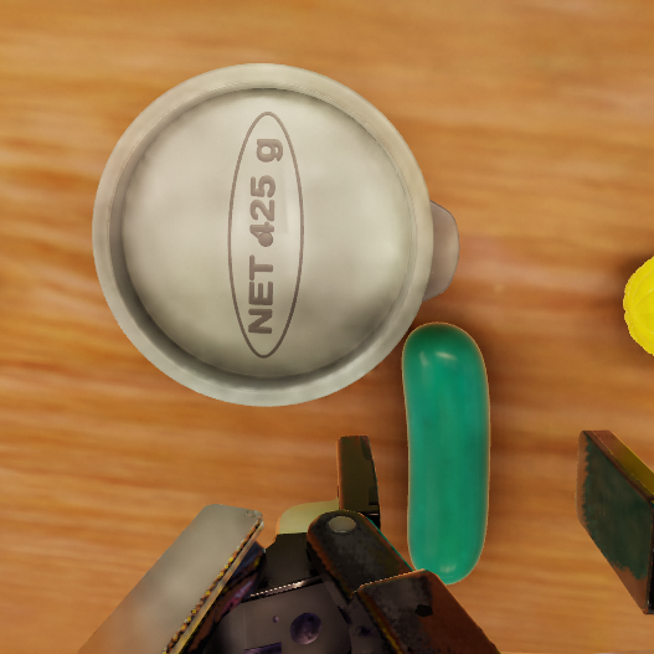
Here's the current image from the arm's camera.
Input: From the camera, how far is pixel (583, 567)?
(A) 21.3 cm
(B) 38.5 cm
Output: (A) 21.3 cm
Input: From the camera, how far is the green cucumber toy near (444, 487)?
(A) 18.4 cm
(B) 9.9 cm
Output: (A) 18.4 cm
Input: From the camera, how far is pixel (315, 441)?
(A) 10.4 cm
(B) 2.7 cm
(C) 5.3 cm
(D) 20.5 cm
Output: (D) 20.5 cm
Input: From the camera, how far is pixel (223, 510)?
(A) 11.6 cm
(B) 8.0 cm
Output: (A) 11.6 cm
